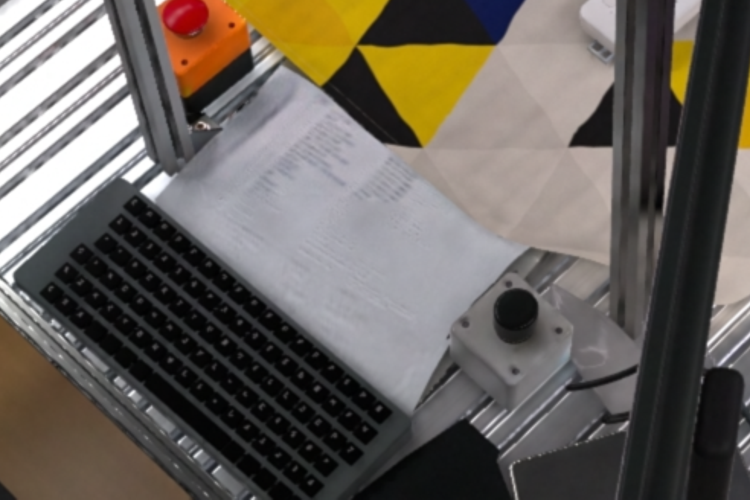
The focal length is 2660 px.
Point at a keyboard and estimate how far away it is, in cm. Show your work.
Pixel: (150, 272)
Endpoints: (162, 414), (263, 294)
Span in the image = √((263 - 162)² + (414 - 294)²) = 157 px
True span ≈ 13.1 cm
Depth = focal length × true span / span in the image = 2660 × 13.1 / 157 = 221.9 cm
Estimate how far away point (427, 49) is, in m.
2.359
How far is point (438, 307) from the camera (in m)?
2.210
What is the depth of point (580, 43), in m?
2.360
